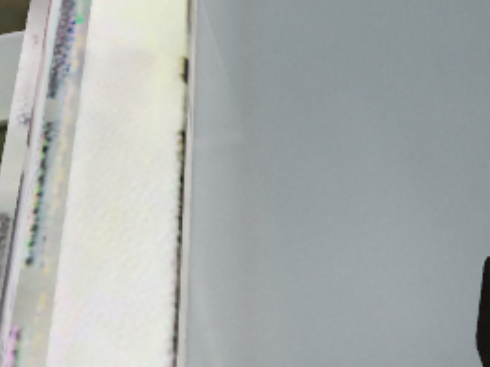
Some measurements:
Counting only the direction the gripper points, the spot at pixel (52,48) is ahead of the jaw tips by 8.1 cm.
The end-effector-frame vertical offset from the gripper line to the spot at pixel (52,48) comes out to 3.1 cm up.
From the hand's current position, the spot at pixel (52,48) is to the left.
